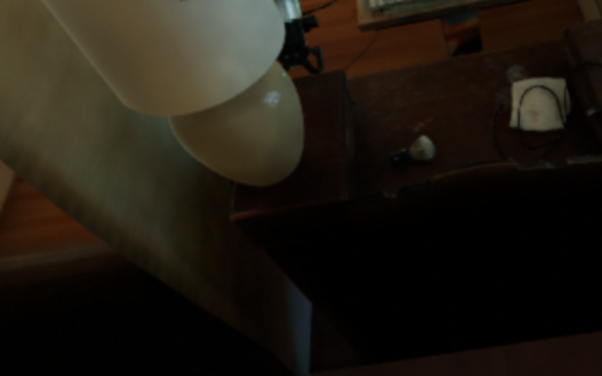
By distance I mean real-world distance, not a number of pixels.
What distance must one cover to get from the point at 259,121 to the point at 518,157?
0.56 metres

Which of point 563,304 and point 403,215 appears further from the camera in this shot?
point 563,304

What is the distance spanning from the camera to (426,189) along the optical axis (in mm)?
1033

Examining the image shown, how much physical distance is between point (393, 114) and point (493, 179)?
1.284ft

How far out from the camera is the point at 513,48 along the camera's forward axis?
1308 millimetres

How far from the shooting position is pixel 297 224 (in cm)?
117.2

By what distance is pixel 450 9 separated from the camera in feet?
4.97

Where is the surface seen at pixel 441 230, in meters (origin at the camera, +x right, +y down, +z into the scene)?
(0.311, 0.098, 1.196)

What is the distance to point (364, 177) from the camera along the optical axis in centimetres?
125.2

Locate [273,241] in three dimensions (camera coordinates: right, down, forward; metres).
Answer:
(-0.054, 0.114, 1.234)

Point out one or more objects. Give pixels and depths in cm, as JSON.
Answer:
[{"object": "folded cloth", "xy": [544, 107], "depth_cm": 115.5}]

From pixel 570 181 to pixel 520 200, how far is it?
109 mm

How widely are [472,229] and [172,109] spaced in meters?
0.68

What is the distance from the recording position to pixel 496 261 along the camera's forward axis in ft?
4.33

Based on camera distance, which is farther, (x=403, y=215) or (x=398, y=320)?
(x=398, y=320)

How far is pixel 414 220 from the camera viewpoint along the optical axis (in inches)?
44.80

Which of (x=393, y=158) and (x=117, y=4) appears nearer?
(x=117, y=4)

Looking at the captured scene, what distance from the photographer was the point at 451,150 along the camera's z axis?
1.21m
